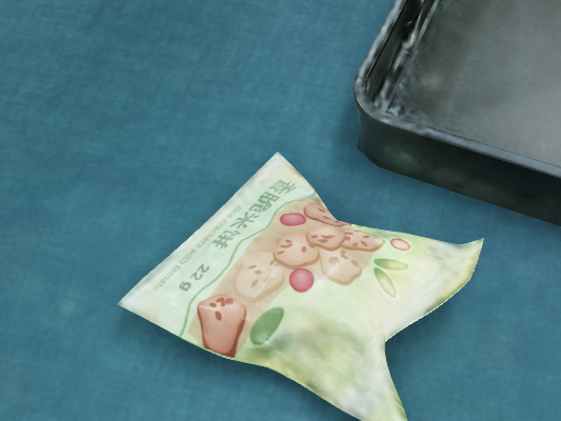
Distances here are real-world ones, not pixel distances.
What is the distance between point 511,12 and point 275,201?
0.558 feet

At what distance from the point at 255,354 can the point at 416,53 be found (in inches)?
7.03

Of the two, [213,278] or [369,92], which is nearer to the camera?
[213,278]

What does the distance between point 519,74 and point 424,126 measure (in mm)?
85

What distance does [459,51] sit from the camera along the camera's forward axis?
1.698 feet

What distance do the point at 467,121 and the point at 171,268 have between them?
0.15 m

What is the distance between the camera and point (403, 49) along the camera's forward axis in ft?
1.69

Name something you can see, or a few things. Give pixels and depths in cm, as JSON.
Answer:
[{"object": "pale green snack bag", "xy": [334, 284], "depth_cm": 39.9}]

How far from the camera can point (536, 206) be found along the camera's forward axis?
17.93 inches

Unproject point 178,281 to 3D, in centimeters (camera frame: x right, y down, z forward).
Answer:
(-3.8, 2.7, 42.3)

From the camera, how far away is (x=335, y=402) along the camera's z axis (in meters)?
0.40

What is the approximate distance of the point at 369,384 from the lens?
0.40 m

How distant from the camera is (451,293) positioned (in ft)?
1.34

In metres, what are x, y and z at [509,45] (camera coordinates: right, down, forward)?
(0.105, -0.076, 0.519)

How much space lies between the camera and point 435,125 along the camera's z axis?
491 millimetres

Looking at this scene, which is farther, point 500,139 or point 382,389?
point 500,139

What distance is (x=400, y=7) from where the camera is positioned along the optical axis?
48.7 centimetres

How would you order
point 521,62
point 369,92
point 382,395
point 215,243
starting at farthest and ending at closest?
point 521,62, point 369,92, point 215,243, point 382,395
